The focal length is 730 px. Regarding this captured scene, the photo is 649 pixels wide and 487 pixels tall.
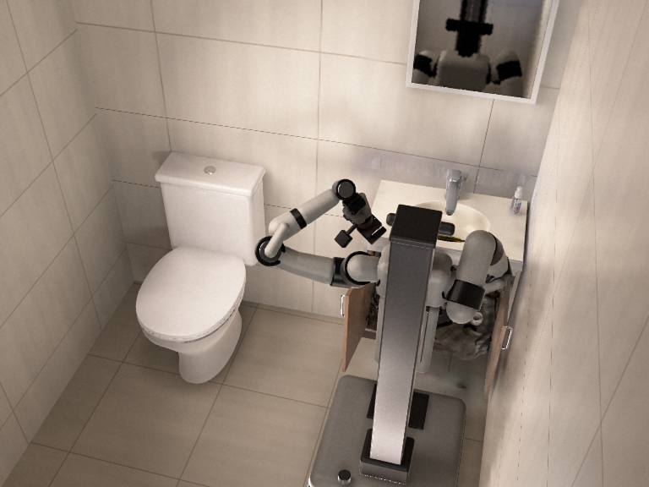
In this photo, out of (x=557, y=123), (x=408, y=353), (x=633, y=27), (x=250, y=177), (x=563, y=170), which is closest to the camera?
(x=633, y=27)

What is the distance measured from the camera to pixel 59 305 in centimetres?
271.3

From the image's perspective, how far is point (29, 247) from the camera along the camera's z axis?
2.45 m

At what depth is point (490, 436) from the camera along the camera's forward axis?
2463 millimetres

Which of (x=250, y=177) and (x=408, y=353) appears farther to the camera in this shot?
(x=250, y=177)

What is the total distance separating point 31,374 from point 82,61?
44.42 inches

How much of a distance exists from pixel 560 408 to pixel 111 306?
2.30m

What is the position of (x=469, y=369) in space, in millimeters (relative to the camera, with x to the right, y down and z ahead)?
(588, 510, 2956)

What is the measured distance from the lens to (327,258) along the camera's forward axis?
83.91 inches

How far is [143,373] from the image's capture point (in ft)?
9.58

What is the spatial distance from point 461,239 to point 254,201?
75.8 centimetres

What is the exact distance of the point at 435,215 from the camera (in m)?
1.75

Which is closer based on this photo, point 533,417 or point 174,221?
point 533,417

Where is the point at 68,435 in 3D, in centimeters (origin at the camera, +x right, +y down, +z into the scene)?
(-94.8, 71.3, 270.1)

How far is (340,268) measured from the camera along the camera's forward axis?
210.9 cm

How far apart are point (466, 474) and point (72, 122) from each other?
1879mm

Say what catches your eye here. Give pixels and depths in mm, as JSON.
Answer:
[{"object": "wooden cabinet door", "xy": [496, 338], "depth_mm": 2364}]

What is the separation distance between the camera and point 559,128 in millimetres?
2040
